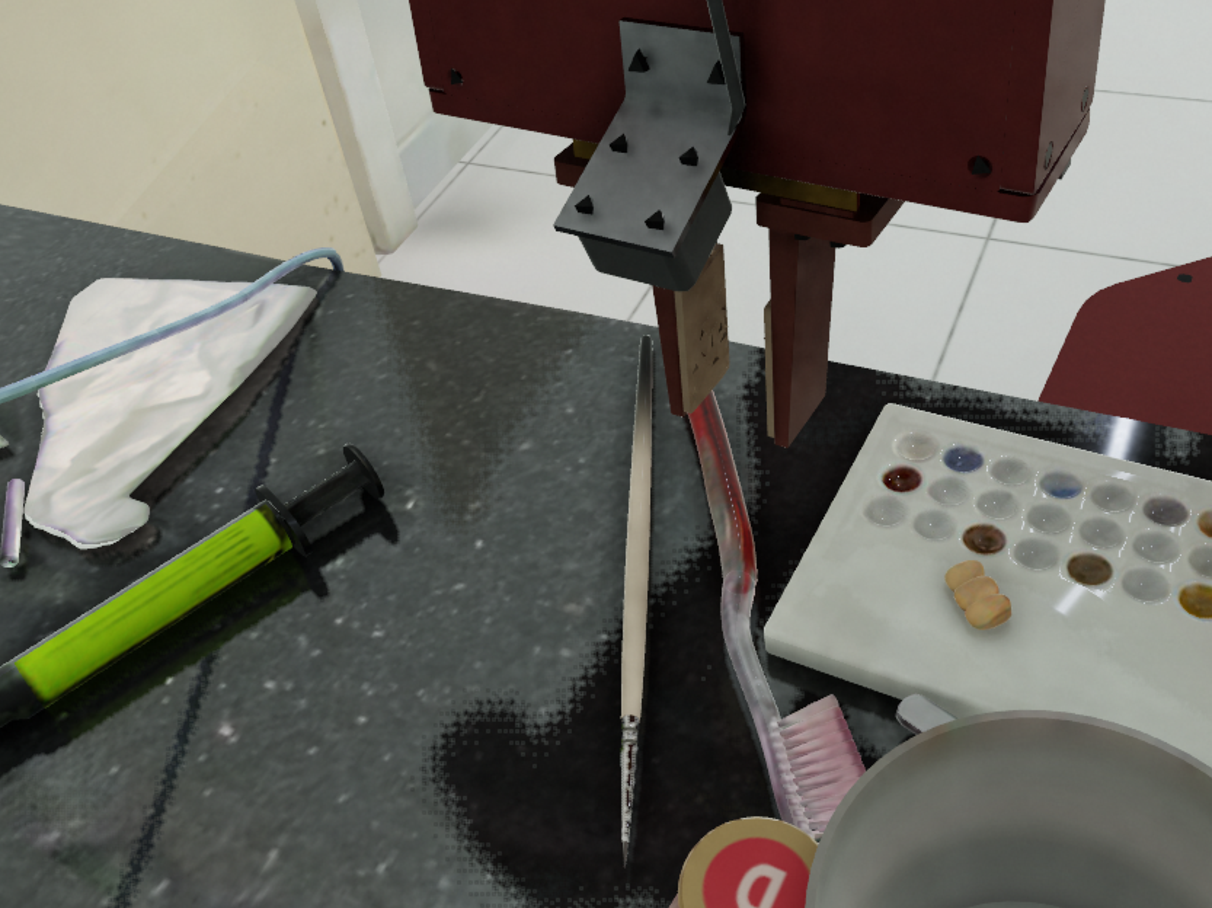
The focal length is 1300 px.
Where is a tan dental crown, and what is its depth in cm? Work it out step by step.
Position in the image: (975, 597)
Edges: (960, 562), (997, 625)
Size in pixels = √((997 − 960)² + (625 − 562)²) = 73 px
Real size ≈ 1.9 cm
Depth = focal length × real size ÷ size in pixels = 1300 × 1.9 ÷ 73 = 33.8 cm
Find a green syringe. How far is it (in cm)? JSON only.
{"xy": [105, 640], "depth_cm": 36.0}
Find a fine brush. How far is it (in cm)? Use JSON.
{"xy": [636, 508], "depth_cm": 37.9}
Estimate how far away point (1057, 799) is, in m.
0.219
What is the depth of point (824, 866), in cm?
19.6
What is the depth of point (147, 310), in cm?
49.8
